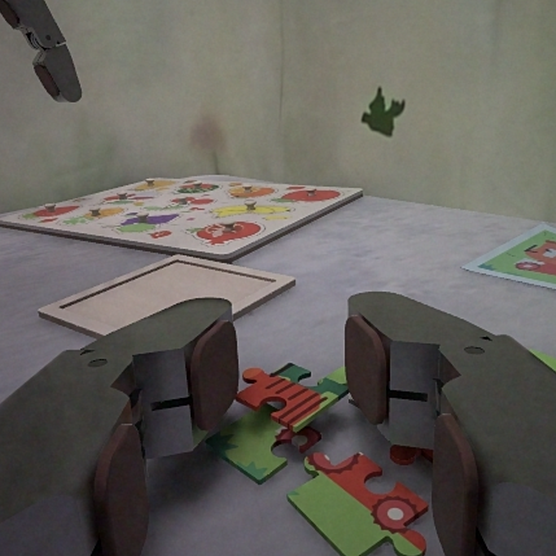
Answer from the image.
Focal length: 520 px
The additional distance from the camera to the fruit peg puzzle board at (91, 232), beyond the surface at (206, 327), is 28.6 centimeters.
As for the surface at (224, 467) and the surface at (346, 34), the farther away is the surface at (346, 34).
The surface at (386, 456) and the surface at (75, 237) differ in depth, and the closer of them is the surface at (386, 456).
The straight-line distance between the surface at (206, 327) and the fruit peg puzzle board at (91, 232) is 32.1 centimeters.
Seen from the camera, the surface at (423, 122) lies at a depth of 48.6 centimeters.
